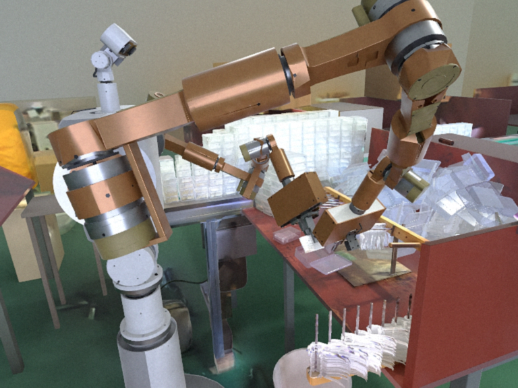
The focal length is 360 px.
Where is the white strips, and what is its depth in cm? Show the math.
Position in the image: (328, 360)
Opposite edges: (309, 361), (350, 366)
Span in pixels = √((350 - 309)² + (366 - 361)²) = 41 px
True span ≈ 7.5 cm
Distance = focal length · true span / span in pixels = 360 · 7.5 / 41 = 65.9 cm
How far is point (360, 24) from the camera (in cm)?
43.4
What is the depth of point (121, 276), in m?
0.865
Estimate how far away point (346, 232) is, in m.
0.829
